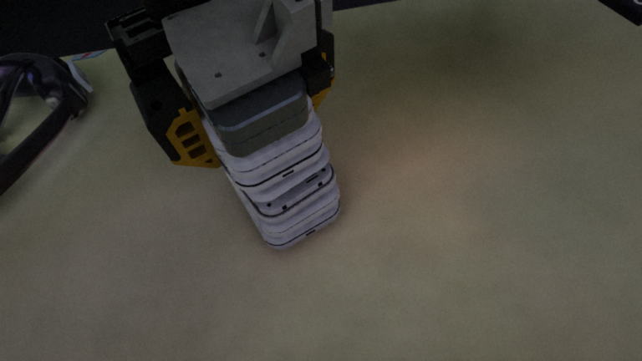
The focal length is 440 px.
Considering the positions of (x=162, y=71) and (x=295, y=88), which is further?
(x=162, y=71)

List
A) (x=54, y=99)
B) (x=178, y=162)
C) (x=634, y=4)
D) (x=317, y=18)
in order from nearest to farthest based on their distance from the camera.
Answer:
(x=317, y=18)
(x=634, y=4)
(x=178, y=162)
(x=54, y=99)

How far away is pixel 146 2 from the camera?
21.5 centimetres

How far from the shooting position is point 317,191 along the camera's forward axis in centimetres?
28.6

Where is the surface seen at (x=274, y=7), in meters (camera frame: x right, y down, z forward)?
(-0.018, -0.067, 0.169)

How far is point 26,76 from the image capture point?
0.44 meters

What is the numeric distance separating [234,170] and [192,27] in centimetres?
8.4

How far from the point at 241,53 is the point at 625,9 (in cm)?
18.4

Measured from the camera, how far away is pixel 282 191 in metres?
0.27

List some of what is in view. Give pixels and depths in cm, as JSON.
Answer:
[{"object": "black headband rig", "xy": [43, 78], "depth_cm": 42.7}]

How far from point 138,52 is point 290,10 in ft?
0.30

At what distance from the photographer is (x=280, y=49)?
168 mm

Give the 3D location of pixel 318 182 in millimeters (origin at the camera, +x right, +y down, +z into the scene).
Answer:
(-1, 1, 284)

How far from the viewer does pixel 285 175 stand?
0.861 feet

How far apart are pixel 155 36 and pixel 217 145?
6.0 centimetres

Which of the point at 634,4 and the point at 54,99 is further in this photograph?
the point at 54,99

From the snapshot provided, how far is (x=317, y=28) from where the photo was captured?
23.8cm

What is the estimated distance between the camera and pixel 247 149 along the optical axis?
18.8cm
